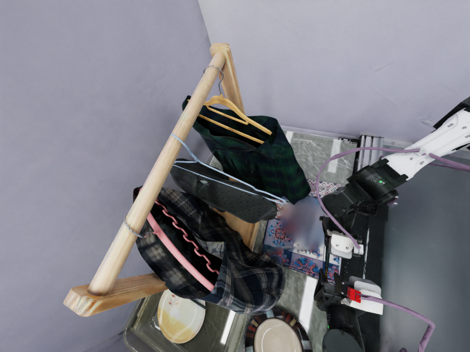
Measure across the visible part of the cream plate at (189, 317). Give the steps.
Real span ≈ 19.5 cm
Edge pixels: (157, 309), (199, 329)
Span in pixels = √((199 - 157)² + (329 - 309)²) = 47 px
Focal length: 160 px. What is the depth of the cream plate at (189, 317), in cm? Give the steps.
Distance from the camera = focal length · real span / span in pixels = 160 · 19.5 / 47 = 66.4 cm
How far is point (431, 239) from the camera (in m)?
0.60
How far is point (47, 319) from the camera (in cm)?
42.8
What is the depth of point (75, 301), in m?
0.20
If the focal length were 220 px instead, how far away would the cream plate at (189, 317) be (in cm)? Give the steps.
Distance from the camera = focal length · real span / span in pixels = 220 · 19.5 / 47 = 91.3 cm
